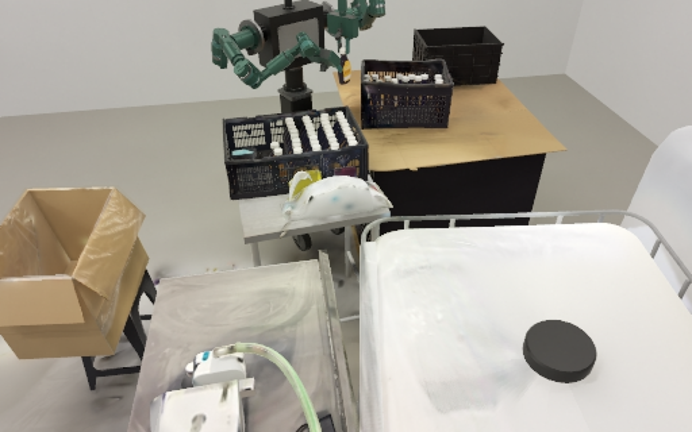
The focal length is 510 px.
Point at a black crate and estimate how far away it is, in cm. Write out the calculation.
Position in the image: (268, 185)
Edge pixels: (224, 160), (367, 144)
Apparent span = √((367 - 224)² + (160 - 144)²) = 144 px
Real span ≈ 68.4 cm
Distance from the camera = focal length · real span / apparent span = 510 · 68.4 / 144 = 242.2 cm
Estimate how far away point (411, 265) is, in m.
1.538
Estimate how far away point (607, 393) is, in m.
1.180
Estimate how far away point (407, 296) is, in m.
1.437
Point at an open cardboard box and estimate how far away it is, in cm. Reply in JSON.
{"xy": [93, 269], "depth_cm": 191.2}
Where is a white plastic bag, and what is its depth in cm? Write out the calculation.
Position in the image: (346, 188)
Edge pixels: (332, 176), (337, 215)
Apparent span = √((337 - 332)² + (215 - 176)²) = 39 px
Real span ≈ 16.4 cm
Distance from the camera = focal length · real span / apparent span = 510 · 16.4 / 39 = 214.5 cm
